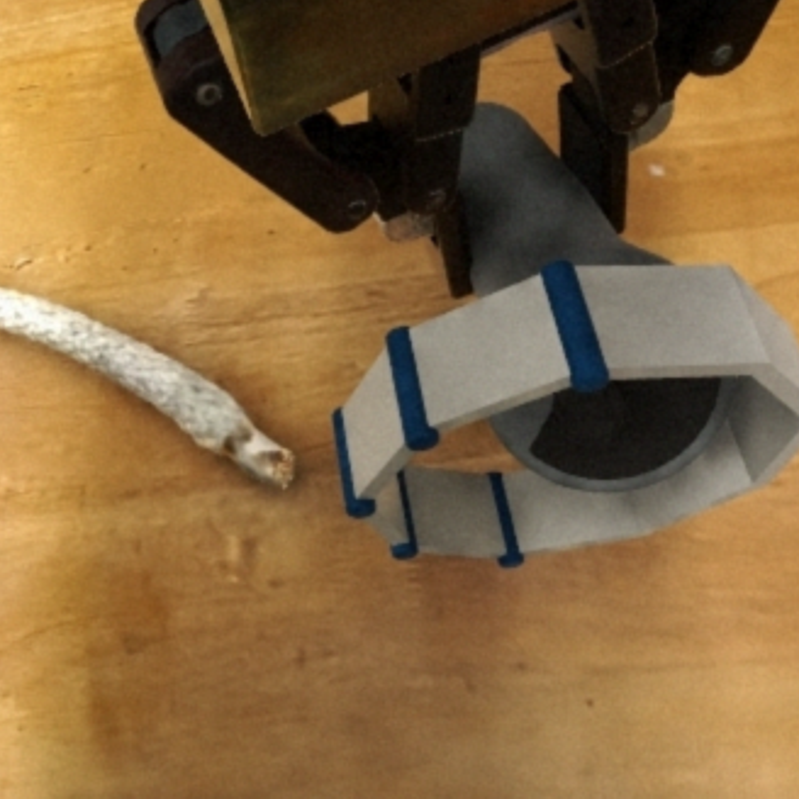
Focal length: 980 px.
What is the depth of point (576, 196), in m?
0.230
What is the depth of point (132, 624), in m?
0.344
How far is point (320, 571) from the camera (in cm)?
33.7
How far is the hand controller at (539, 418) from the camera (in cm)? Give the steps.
Physical span ~ 7.9 cm
Edge pixels: (441, 555), (657, 255)
Span in pixels = sqrt((657 - 441)**2 + (555 - 255)**2) = 370 px
Distance = focal length * physical span / span in pixels = 980 * 7.9 / 370 = 20.9 cm
